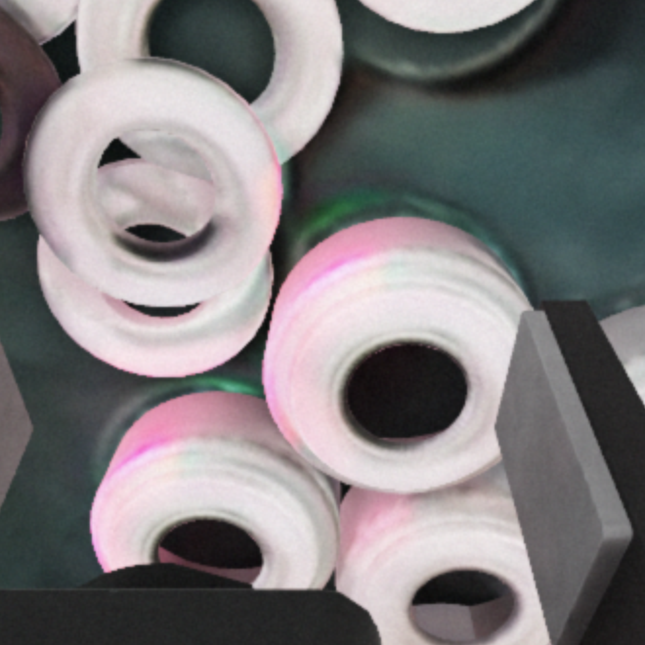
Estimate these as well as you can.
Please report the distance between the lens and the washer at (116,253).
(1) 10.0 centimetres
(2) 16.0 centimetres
2
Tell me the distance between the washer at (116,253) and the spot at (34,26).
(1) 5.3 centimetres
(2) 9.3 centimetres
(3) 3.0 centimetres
1
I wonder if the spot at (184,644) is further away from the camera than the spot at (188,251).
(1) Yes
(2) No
2
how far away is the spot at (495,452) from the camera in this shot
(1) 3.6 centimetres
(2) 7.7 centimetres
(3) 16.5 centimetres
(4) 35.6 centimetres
3
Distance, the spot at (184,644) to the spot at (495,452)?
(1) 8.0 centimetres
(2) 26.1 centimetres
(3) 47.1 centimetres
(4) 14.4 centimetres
4
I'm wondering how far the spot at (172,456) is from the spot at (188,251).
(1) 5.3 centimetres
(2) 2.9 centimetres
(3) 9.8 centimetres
1
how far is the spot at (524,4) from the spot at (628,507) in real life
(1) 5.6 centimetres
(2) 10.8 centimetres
2
